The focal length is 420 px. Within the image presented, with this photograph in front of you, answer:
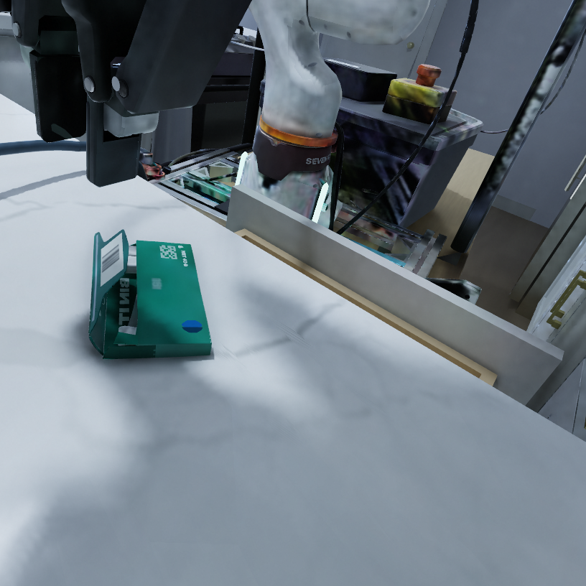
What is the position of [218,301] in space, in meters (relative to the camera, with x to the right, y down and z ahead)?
(-0.045, 0.005, 0.247)

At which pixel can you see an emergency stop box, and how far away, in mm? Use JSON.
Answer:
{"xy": [401, 92], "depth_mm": 738}

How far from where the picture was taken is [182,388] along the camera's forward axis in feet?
0.625

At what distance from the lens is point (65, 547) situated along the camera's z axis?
0.431 feet

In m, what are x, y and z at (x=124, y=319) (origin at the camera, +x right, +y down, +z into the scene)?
(-0.088, 0.014, 0.214)

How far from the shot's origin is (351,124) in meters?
0.724

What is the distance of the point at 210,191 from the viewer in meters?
0.748

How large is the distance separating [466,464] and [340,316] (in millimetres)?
103

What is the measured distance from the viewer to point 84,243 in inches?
10.33

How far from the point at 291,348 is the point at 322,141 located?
43.7 cm

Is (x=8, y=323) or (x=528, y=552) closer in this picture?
(x=528, y=552)

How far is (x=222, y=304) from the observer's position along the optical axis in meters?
0.246

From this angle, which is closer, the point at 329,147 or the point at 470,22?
the point at 470,22

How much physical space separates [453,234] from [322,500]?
814 millimetres

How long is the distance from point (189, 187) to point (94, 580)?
28.71 inches

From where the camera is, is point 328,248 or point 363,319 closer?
point 363,319

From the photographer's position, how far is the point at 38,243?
25.1cm

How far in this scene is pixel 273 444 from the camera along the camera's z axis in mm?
180
